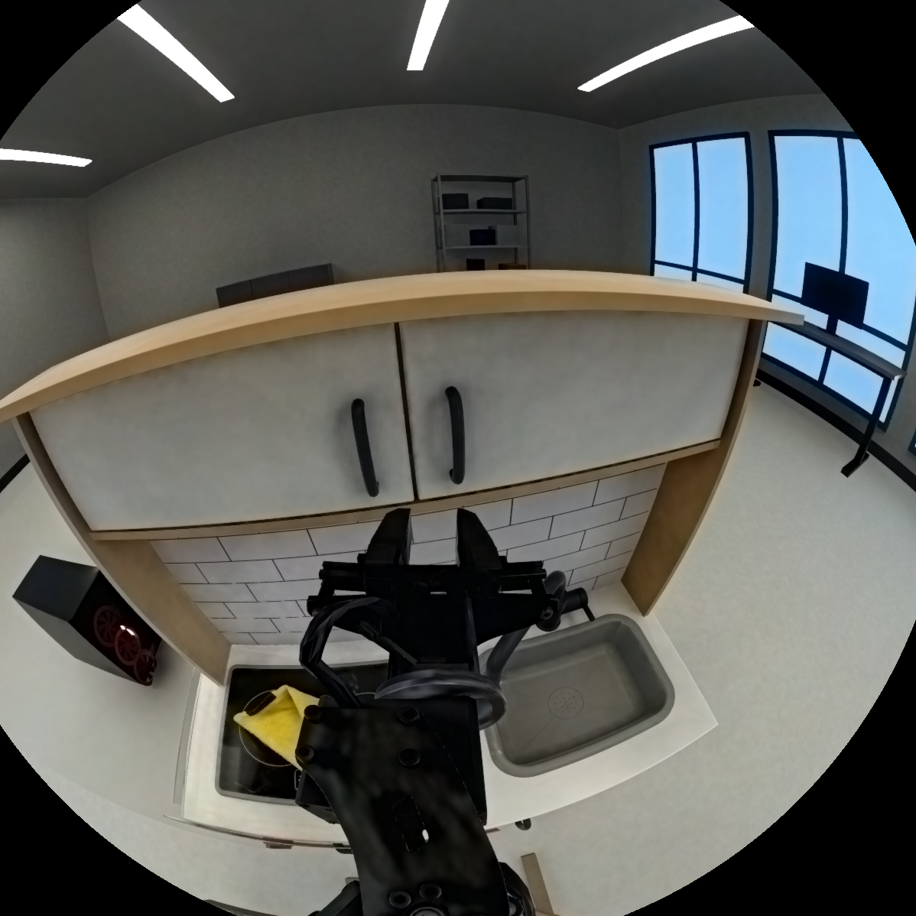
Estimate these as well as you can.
in-plane offset from the gripper axis to the point at (x=194, y=570): 268 millimeters left / 143 millimeters down.
the point at (x=194, y=570) distance along gripper axis: 96 millimeters.
the point at (x=590, y=672) horizontal offset from tool tip: 229 millimeters right.
